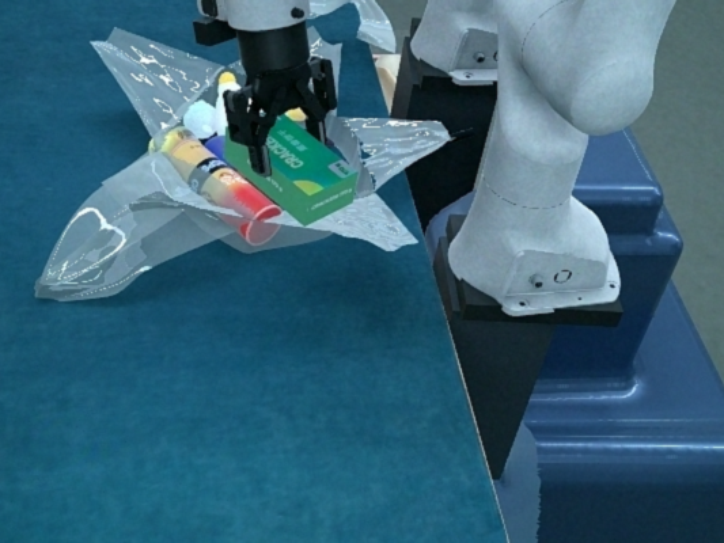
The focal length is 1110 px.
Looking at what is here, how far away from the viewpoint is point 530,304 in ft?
4.486

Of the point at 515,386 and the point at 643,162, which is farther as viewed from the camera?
the point at 643,162

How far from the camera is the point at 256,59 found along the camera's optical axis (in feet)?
3.830

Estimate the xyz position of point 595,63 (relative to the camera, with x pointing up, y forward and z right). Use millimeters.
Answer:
(208, 1102, 233)

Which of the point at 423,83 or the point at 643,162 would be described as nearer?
the point at 643,162

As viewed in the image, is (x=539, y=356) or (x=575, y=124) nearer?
(x=575, y=124)

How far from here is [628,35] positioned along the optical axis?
1107 mm

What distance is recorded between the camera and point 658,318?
6.404 feet

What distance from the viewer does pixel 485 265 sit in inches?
53.58

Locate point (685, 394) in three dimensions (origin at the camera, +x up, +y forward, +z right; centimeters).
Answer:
(-20.4, 182.5, 53.6)

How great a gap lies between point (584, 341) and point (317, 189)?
696mm

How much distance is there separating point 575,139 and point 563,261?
168 mm

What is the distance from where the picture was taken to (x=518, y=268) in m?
1.342

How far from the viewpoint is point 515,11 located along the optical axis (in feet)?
3.948

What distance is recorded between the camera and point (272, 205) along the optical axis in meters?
1.388

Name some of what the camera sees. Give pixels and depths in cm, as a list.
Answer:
- bag (179, 197): 138.0 cm

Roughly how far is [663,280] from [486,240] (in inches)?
17.44

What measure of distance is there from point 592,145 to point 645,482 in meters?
0.527
